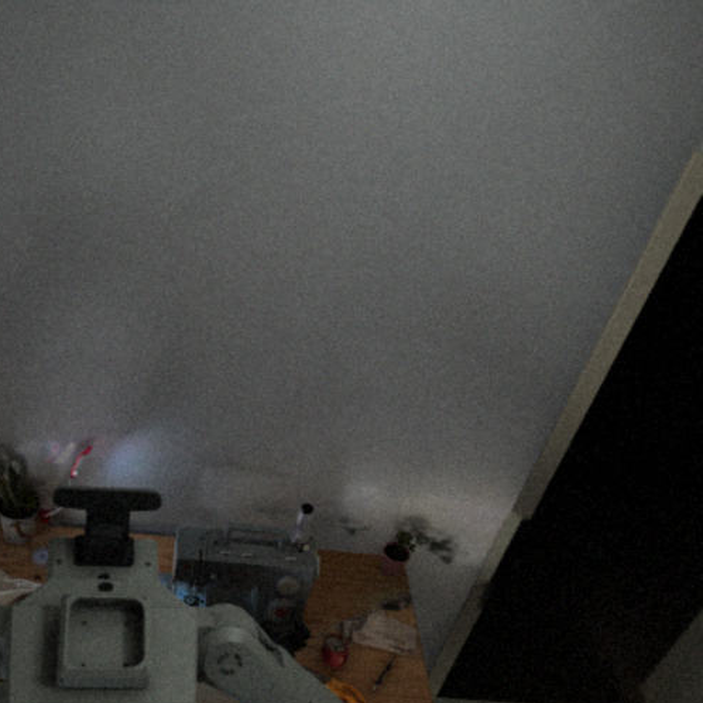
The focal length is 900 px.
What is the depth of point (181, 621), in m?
1.340
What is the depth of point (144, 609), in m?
1.286
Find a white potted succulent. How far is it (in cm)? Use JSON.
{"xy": [27, 506], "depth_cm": 247.8}
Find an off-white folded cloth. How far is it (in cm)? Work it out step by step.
Position in the image: (405, 641)
Edge pixels: (340, 622), (416, 640)
Span in pixels = √((416 − 340)² + (640 − 622)²) = 78 px
Real span ≈ 21.3 cm
Depth = focal length × real span ÷ span in pixels = 900 × 21.3 ÷ 78 = 245.8 cm
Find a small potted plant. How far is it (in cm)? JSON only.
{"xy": [393, 554], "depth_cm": 267.6}
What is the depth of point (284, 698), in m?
1.563
